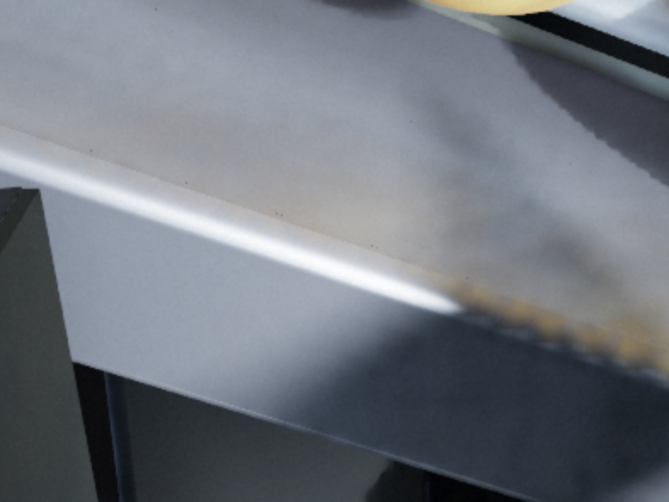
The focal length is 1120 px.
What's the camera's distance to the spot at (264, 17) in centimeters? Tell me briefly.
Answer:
Roughly 15.8 cm.
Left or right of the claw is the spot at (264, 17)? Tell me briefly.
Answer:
From what I can see, left.
